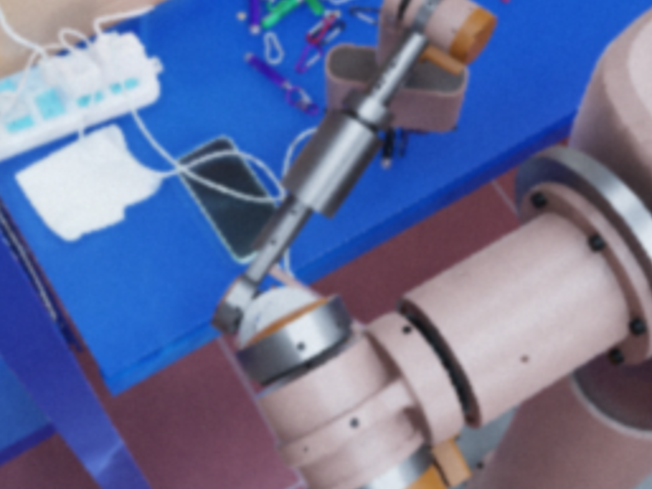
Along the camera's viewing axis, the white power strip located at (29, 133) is 133.0cm out.
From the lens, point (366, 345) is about 71.2cm away.
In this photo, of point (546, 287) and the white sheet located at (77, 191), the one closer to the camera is point (546, 287).
